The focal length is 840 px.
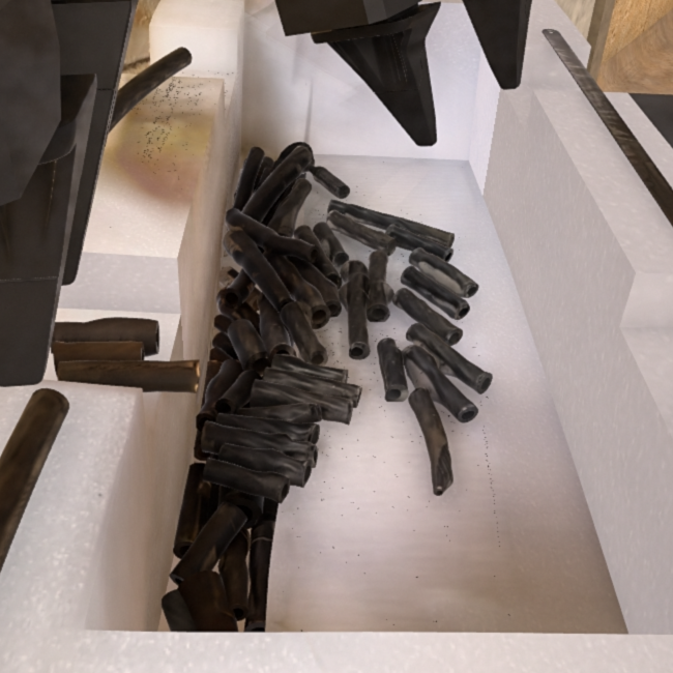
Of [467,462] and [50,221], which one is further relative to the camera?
[467,462]

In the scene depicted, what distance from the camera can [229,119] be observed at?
532mm

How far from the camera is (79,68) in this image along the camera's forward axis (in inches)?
7.74

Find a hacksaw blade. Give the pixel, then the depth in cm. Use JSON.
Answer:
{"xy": [669, 200], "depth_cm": 38.8}

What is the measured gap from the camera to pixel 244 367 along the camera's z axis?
45.9 centimetres

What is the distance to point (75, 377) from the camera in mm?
296

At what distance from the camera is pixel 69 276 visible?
22.1 cm

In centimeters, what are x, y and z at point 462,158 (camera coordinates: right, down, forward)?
(10.3, -14.5, 68.7)

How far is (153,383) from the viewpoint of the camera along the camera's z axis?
0.300 metres

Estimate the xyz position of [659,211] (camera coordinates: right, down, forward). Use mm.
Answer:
(147, -57, 385)

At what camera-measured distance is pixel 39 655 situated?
0.626 ft

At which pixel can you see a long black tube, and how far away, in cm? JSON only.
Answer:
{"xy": [168, 67], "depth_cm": 48.0}

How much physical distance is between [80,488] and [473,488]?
0.210 metres

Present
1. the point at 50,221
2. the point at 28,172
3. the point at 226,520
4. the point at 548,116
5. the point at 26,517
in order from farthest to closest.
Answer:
the point at 548,116
the point at 226,520
the point at 26,517
the point at 50,221
the point at 28,172

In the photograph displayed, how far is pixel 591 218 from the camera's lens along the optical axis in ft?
1.297

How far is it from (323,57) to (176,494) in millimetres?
403

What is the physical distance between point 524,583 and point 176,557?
0.151 m

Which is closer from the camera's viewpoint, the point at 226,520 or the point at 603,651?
the point at 603,651

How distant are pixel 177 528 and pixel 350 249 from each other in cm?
25.0
